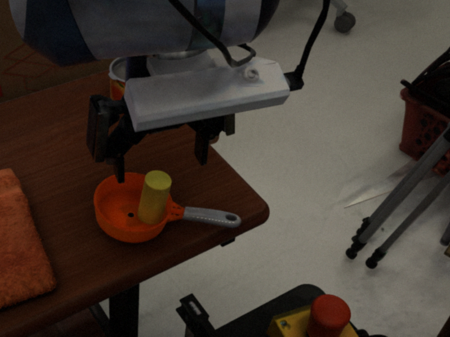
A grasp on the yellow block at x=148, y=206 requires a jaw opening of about 0.029 m.
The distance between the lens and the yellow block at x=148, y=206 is 0.718 m.
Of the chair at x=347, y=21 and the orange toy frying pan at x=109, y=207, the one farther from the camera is the chair.
